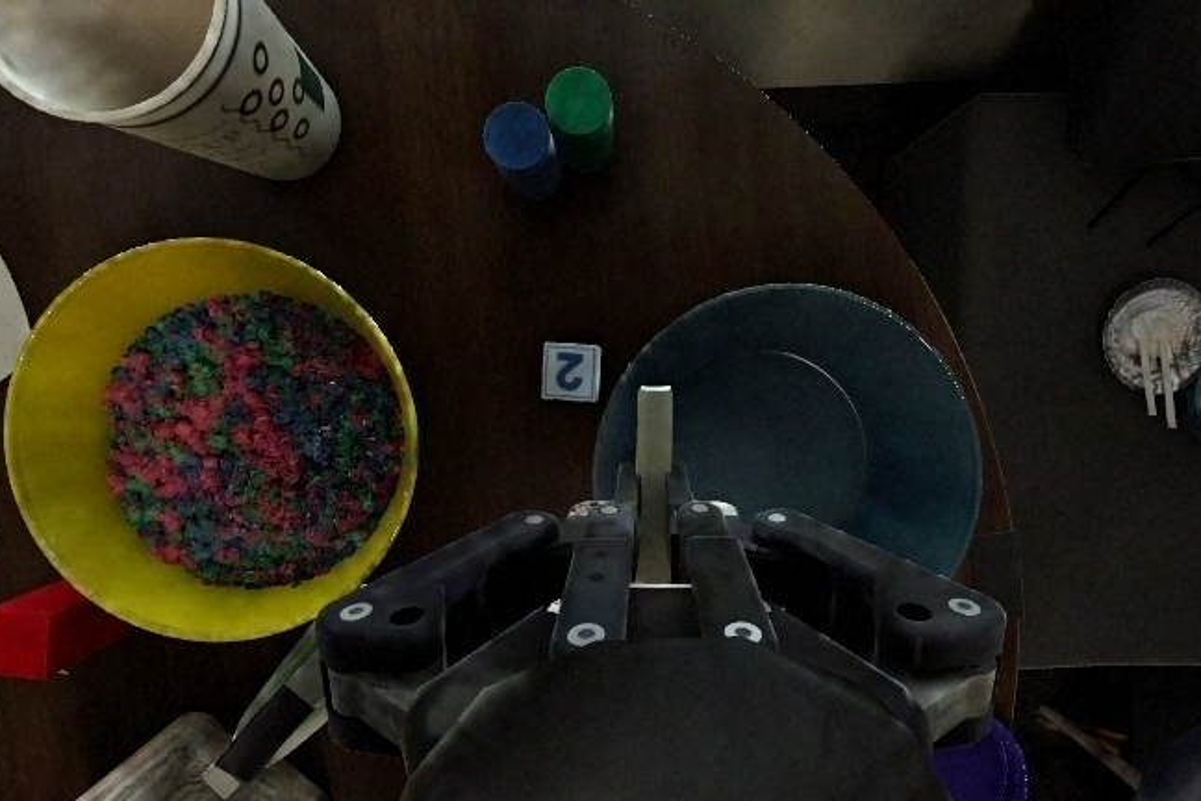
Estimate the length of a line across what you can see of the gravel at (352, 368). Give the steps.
Physical span: about 3.5 cm
Edge pixels: (327, 348), (383, 394)
Apparent span = sqrt((383 - 327)^2 + (394 - 348)^2) = 72 px
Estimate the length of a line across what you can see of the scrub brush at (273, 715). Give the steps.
Physical span: about 3.2 cm
Edge pixels: (253, 700), (304, 739)
Apparent span = sqrt((304 - 253)^2 + (739 - 700)^2) = 64 px
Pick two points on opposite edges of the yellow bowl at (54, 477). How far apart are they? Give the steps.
Physical span: about 17.4 cm
Edge pixels: (68, 581), (352, 297)
Apparent span = sqrt((352 - 68)^2 + (581 - 297)^2) = 402 px
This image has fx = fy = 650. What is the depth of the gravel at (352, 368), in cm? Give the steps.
Depth = focal length * physical span / apparent span = 650 * 3.5 / 72 = 31.6 cm
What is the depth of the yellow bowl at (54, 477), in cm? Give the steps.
Depth = focal length * physical span / apparent span = 650 * 17.4 / 402 = 28.1 cm
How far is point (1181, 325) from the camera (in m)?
1.027
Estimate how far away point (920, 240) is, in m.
1.186
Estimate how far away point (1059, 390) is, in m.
1.037
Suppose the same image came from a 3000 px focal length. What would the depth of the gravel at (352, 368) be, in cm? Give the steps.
Depth = focal length * physical span / apparent span = 3000 * 3.5 / 72 = 145.8 cm
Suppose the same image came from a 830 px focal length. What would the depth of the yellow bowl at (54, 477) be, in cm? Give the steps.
Depth = focal length * physical span / apparent span = 830 * 17.4 / 402 = 35.9 cm
